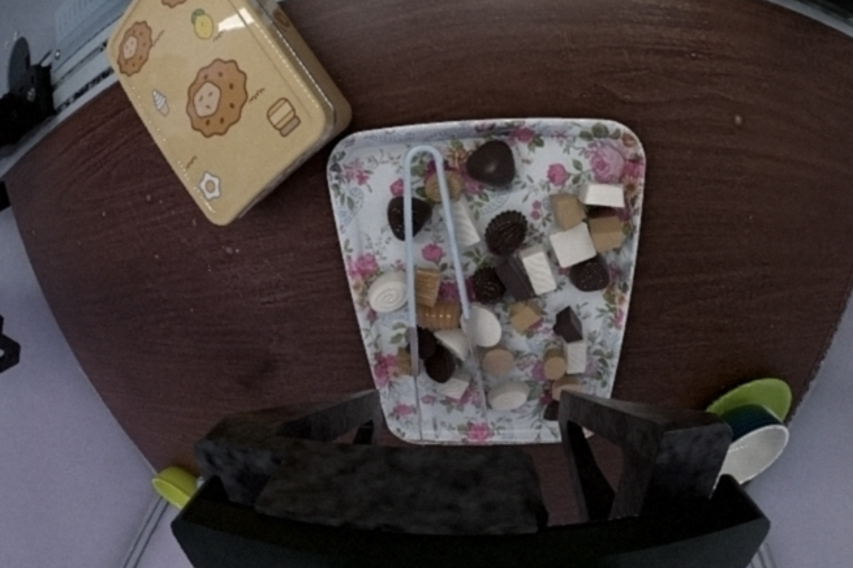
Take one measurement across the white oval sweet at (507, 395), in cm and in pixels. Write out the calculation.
True size ≈ 3.8 cm
Endpoints: (487, 395), (528, 395)
Size in the image = 528 − 487 = 41 px
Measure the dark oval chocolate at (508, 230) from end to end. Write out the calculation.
True size ≈ 3.4 cm
Endpoints: (487, 247), (525, 218)
Size in the image = √((525 − 487)² + (247 − 218)²) = 48 px
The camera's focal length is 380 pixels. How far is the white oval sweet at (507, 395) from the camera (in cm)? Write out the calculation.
Distance from the camera = focal length × true size / size in the image = 380 × 3.8 / 41 = 35.2 cm
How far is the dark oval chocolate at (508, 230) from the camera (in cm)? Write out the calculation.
Distance from the camera = focal length × true size / size in the image = 380 × 3.4 / 48 = 26.9 cm
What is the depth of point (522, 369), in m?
0.338
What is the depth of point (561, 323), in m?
0.289
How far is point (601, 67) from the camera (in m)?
0.211
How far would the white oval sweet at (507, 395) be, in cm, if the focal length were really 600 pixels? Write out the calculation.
Distance from the camera = focal length × true size / size in the image = 600 × 3.8 / 41 = 55.6 cm
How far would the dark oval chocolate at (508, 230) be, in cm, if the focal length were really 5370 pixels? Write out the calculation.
Distance from the camera = focal length × true size / size in the image = 5370 × 3.4 / 48 = 380.4 cm
